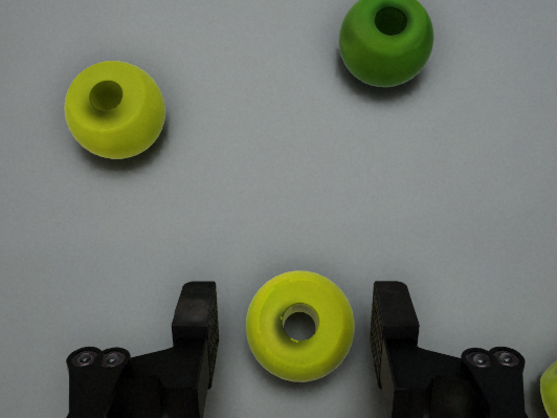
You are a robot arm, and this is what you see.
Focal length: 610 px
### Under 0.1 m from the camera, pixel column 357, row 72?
nope

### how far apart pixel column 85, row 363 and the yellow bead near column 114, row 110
0.073 m

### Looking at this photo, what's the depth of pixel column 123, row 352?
0.126 m

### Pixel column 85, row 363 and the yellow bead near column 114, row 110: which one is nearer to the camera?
pixel column 85, row 363

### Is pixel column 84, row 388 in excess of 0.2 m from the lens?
nope

